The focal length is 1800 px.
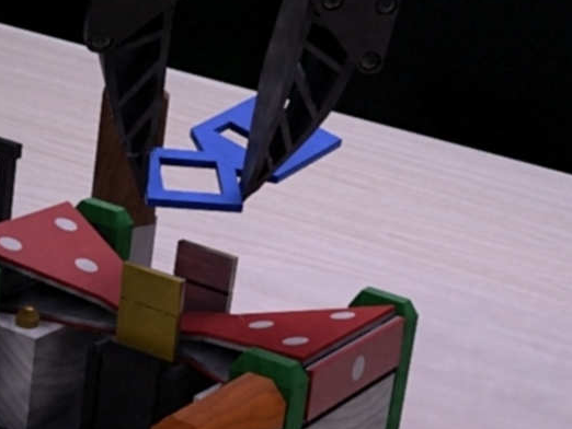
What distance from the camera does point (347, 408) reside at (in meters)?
0.506

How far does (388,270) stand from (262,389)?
289 millimetres

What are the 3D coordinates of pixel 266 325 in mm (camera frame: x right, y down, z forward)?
(-5, 32, 513)

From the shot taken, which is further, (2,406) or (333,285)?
(333,285)

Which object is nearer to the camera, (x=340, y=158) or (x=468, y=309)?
(x=468, y=309)

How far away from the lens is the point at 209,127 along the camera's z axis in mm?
555

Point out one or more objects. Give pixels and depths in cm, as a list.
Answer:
- blue slotted plate (232,154): 54.4 cm
- rack (8,159): 69.2 cm

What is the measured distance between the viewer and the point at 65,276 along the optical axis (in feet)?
1.741

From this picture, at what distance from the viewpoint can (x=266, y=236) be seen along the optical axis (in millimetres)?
768

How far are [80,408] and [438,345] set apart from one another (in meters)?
0.173

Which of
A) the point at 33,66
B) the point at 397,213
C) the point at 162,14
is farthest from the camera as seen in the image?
the point at 33,66

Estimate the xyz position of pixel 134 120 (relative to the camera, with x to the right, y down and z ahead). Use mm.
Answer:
(-42, -26, 499)

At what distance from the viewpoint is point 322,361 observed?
48.3 cm

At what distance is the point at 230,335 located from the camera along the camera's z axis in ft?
1.658

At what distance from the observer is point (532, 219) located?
2.778 feet

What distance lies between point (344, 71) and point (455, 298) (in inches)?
9.72

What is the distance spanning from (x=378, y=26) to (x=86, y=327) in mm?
126

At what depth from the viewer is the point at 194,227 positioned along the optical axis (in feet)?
2.518
